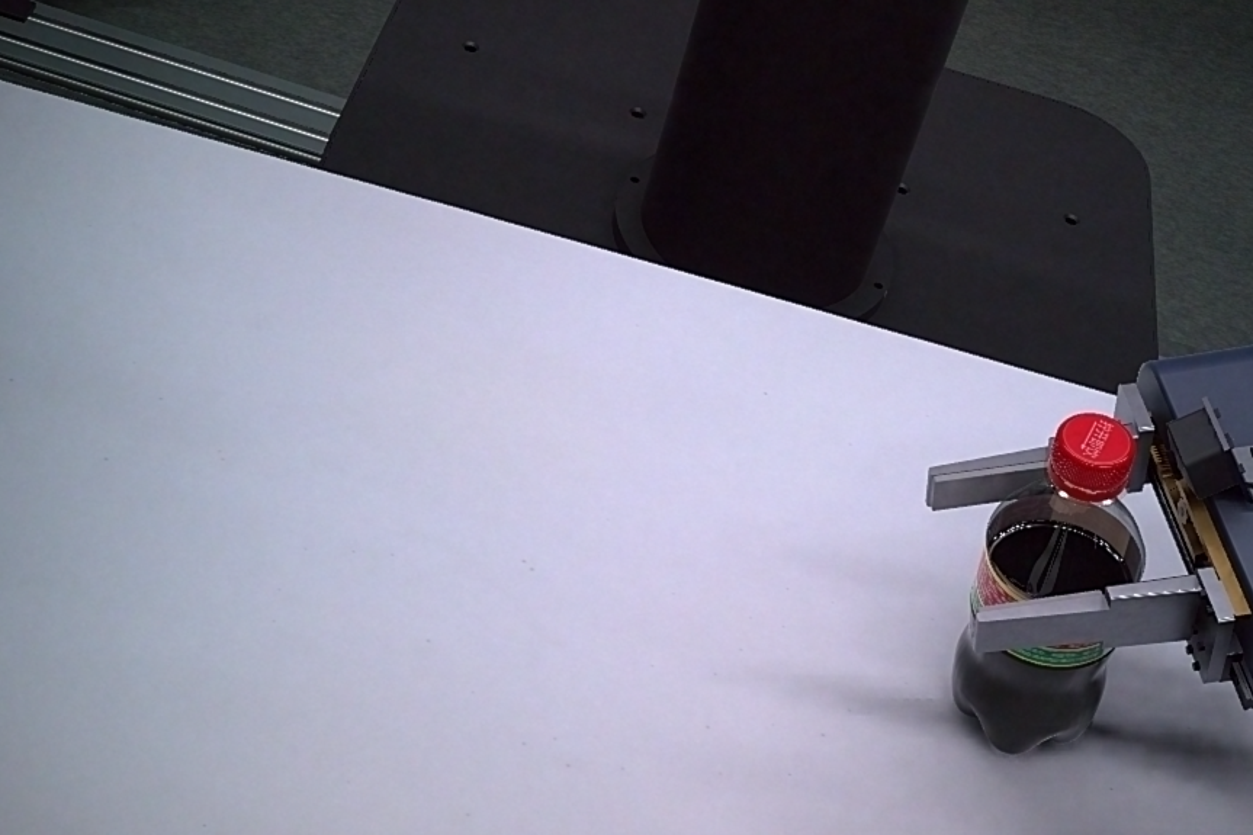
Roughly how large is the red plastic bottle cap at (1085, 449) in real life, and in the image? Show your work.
Actual size ≈ 3.0 cm
Endpoints: (1052, 441), (1132, 461)
Apparent size = √((1132 - 1052)² + (461 - 441)²) = 82 px
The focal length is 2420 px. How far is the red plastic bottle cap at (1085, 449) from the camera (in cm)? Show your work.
Distance from the camera = focal length × actual size / apparent size = 2420 × 3.0 / 82 = 88.5 cm
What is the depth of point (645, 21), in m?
1.80
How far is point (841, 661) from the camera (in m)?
1.00
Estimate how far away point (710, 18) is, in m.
1.48
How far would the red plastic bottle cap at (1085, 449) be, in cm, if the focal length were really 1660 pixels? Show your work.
Distance from the camera = focal length × actual size / apparent size = 1660 × 3.0 / 82 = 60.7 cm
